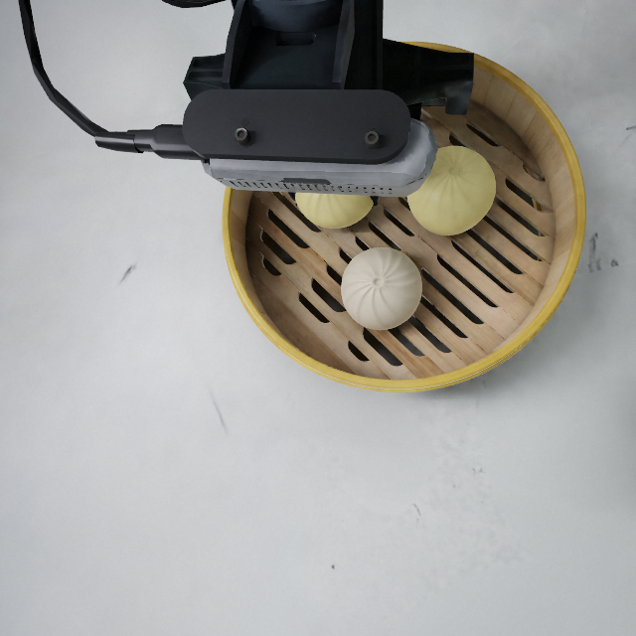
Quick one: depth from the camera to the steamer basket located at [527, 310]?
273 millimeters

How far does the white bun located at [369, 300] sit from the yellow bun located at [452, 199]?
79 millimeters

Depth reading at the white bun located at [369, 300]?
253 millimeters

